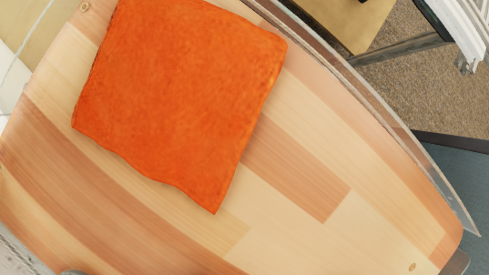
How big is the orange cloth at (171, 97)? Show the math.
Physical span ≈ 10.7 cm
Endpoints: (138, 172), (213, 4)
Span in pixels = √((213 − 138)² + (172 − 4)²) = 184 px
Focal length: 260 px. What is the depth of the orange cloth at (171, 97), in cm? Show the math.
Depth = focal length × physical span ÷ span in pixels = 260 × 10.7 ÷ 184 = 15.1 cm
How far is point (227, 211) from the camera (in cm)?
15.3
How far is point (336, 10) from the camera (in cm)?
50.5
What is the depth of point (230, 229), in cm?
15.4
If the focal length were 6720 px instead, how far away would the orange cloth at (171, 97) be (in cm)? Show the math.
Depth = focal length × physical span ÷ span in pixels = 6720 × 10.7 ÷ 184 = 390.8 cm
